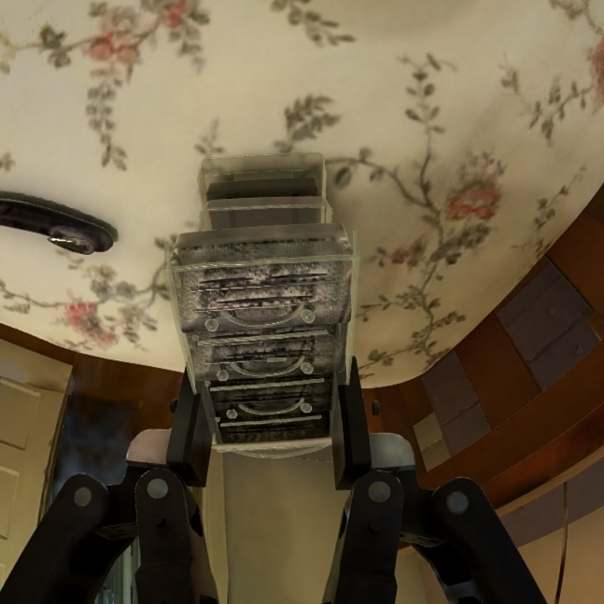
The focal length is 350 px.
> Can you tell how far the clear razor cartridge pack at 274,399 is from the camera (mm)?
about 102 mm
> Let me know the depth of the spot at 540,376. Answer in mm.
about 1194 mm
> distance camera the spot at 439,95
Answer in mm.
about 123 mm
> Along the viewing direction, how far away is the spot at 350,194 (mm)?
about 151 mm
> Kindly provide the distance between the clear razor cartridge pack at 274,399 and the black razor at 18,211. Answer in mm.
about 136 mm
